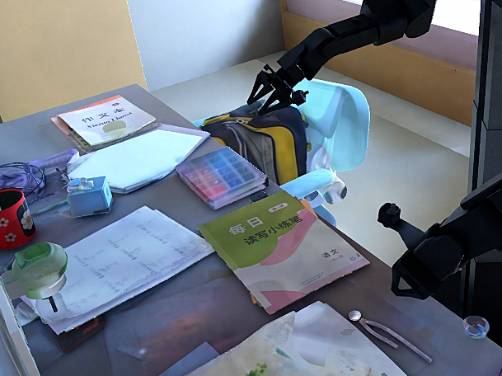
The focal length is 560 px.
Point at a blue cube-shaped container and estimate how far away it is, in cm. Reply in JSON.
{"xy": [96, 190], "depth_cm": 119.0}
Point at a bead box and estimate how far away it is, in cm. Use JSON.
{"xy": [217, 183], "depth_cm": 125.3}
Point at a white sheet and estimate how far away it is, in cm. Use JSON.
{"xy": [326, 322], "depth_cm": 87.8}
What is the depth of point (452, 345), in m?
0.85
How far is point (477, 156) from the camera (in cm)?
120.9
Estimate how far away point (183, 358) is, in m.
0.86
